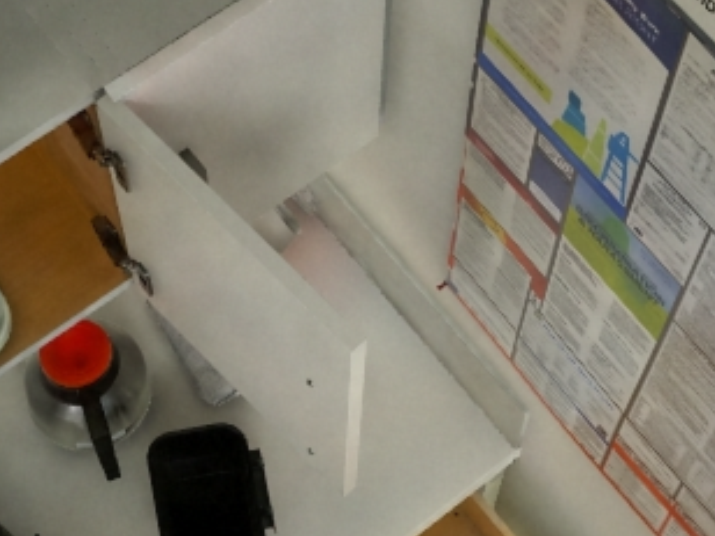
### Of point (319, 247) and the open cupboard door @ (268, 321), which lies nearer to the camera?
open cupboard door @ (268, 321)

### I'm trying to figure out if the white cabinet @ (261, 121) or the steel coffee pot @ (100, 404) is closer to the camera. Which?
white cabinet

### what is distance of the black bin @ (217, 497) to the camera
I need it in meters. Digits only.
2.62

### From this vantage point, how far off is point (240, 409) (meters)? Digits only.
2.67

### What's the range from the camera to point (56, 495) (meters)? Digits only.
2.62

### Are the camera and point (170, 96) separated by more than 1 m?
yep

